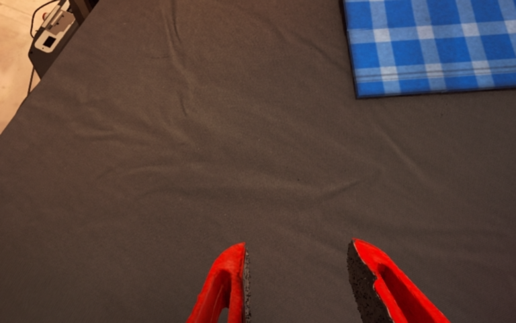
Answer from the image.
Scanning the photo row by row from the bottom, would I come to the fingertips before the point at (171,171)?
yes
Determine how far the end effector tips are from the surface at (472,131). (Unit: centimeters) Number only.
25.4
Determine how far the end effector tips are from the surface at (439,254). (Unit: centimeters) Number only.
20.5
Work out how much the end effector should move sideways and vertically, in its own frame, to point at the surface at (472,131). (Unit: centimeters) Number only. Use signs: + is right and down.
[17.1, 2.5]
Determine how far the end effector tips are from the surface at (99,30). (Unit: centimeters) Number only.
31.5
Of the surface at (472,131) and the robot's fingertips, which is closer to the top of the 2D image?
the surface at (472,131)
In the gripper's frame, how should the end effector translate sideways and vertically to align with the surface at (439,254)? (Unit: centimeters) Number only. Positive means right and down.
[12.8, 10.2]
